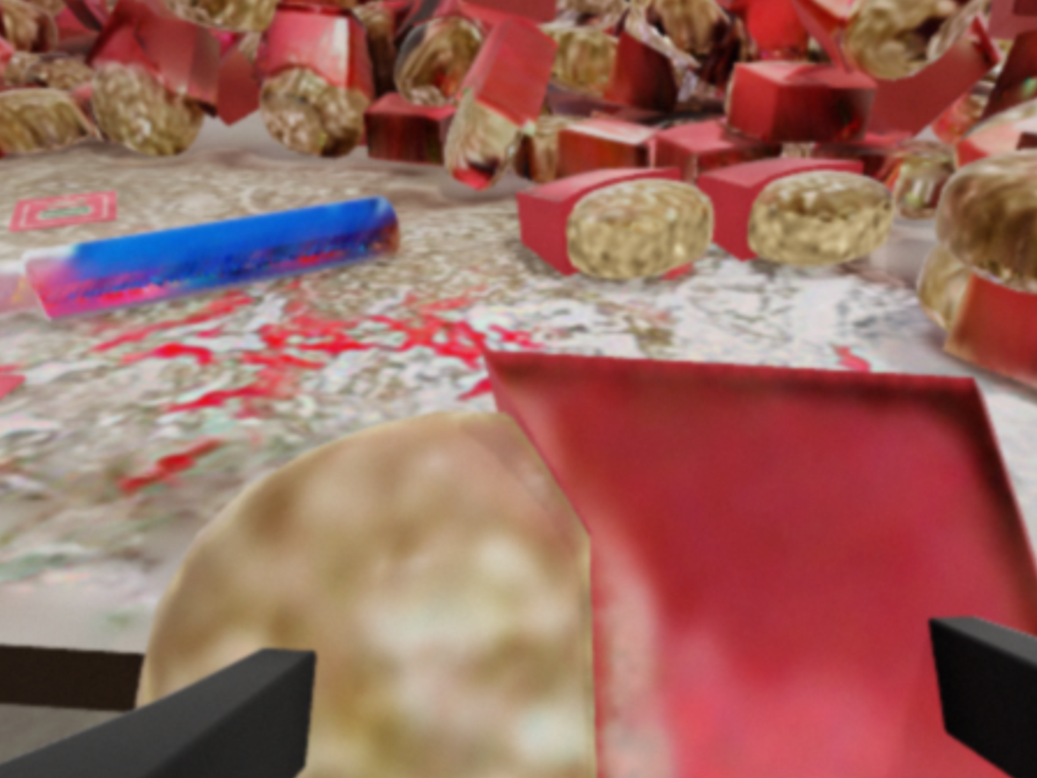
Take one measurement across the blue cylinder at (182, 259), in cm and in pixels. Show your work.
Physical size ≈ 2.8 cm
Edge pixels: (177, 227), (188, 296)
Size in pixels = sqrt((188 - 177)^2 + (296 - 227)^2) = 70 px
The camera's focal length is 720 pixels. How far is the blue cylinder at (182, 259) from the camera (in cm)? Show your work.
Depth = focal length * physical size / size in pixels = 720 * 2.8 / 70 = 28.8 cm
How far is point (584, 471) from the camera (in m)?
0.07
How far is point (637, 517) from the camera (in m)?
0.07
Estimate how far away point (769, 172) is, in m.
0.36
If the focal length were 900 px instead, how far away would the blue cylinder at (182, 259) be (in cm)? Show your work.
Depth = focal length * physical size / size in pixels = 900 * 2.8 / 70 = 36.0 cm
